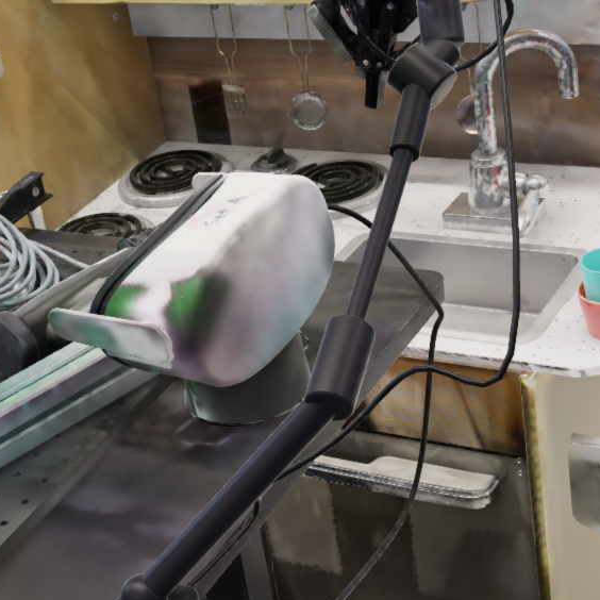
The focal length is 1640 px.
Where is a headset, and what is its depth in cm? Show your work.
Location: (189, 271)
Edges: (127, 366), (318, 187)
Size in the image = √((318 − 127)² + (366 − 187)²) = 262 px
Physical size ≈ 18.3 cm
Distance from the camera = focal length × physical size / size in the image = 1640 × 18.3 / 262 = 114.5 cm
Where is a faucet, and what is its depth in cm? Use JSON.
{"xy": [521, 38], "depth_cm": 155.9}
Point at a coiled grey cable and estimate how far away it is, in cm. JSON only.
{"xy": [3, 234], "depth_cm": 141.8}
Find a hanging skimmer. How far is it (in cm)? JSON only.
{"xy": [303, 116], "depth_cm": 181.5}
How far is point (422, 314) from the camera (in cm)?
125.7
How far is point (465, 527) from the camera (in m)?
1.564
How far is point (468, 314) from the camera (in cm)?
164.6
